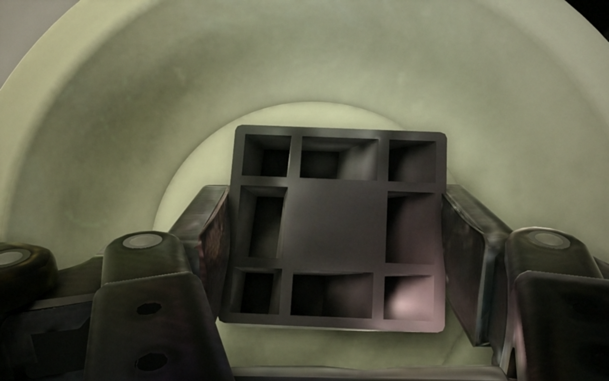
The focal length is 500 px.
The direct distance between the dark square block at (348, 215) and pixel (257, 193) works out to 2.6 centimetres.
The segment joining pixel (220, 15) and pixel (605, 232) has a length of 10.3 centimetres.
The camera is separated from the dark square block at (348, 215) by 11.0 centimetres.
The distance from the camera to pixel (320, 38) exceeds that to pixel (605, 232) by 3.0 centimetres.
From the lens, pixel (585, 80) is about 10.9 centimetres away.
